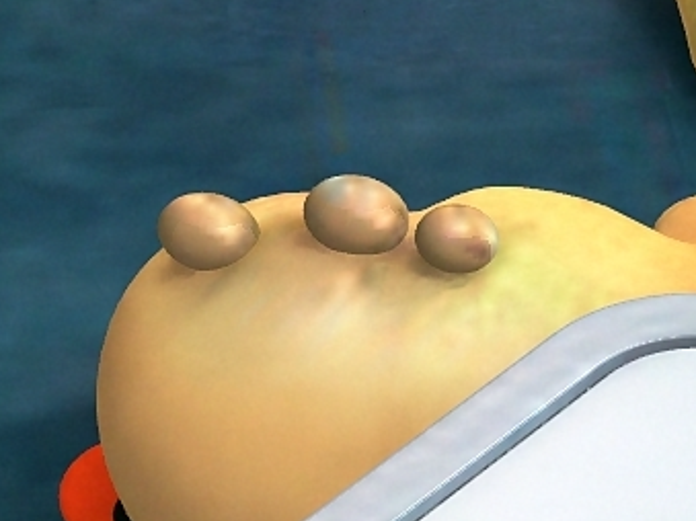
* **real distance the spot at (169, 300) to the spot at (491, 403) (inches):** 7
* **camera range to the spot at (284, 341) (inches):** 27
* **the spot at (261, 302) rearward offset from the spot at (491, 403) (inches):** 6
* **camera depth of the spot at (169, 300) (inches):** 28
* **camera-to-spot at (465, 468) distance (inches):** 21
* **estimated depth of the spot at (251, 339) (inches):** 27
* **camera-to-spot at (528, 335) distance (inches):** 27
